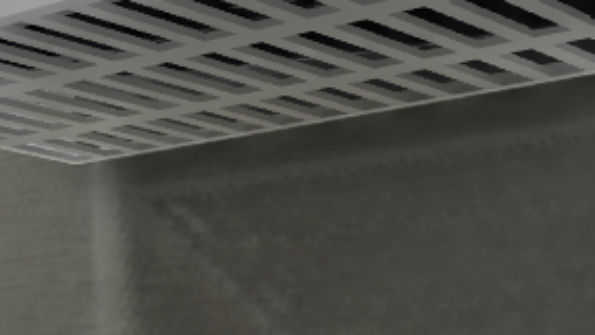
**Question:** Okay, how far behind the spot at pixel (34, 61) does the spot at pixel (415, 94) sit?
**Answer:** 3.4 cm

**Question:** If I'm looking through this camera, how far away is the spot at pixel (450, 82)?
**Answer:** 24.5 cm

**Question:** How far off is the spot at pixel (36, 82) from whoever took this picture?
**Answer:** 22.1 cm

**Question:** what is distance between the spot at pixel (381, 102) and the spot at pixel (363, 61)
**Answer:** 3.1 cm

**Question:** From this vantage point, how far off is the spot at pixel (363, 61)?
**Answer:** 21.5 cm

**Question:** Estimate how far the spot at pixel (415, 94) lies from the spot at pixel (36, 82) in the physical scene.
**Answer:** 6.6 cm

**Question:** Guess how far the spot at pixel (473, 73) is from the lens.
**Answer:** 22.4 cm

